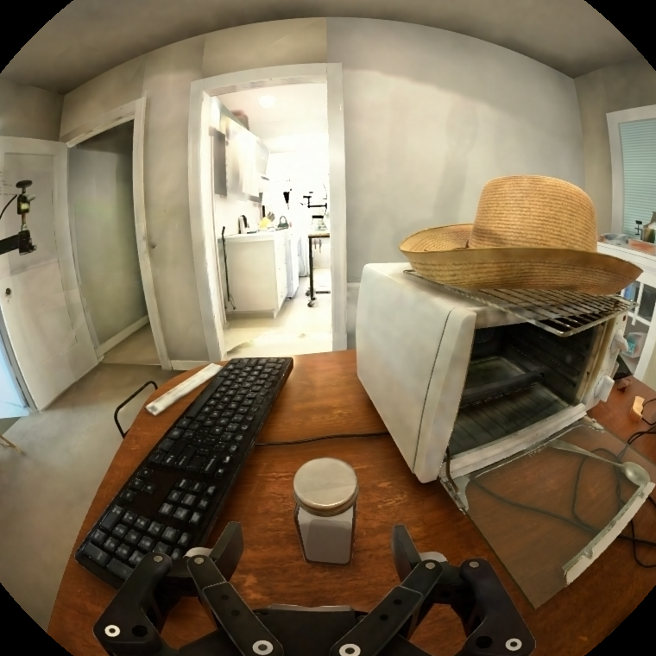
Prompt: How far away does the spot at 646,349 sit from the point where this was shot?
Response: 88.2cm

Prompt: What distance separates the straw hat at pixel 520,238 from the white strip at pixel 211,368?
Response: 53.1cm

Prompt: How far does the camera sit from the white toaster oven at pixel 540,510?
Response: 17.7cm

Prompt: nearer the camera? the spot at 50,480 or the white strip at pixel 211,368
Response: the white strip at pixel 211,368

Prompt: the black keyboard at pixel 197,477 further from lens than the straw hat at pixel 520,238
Write 1 for yes and 0 for no.
Response: 1

Prompt: Which is the closer of the two, the spot at 268,526 or the spot at 594,259?
Response: the spot at 594,259

Prompt: How far away from the viewer does the wire rack at pixel 458,291 sit?
Response: 23.0cm

Prompt: Tell me if the spot at 211,288 is beyond 240cm from the camera. Write 1 for yes and 0 for no.
Response: 0

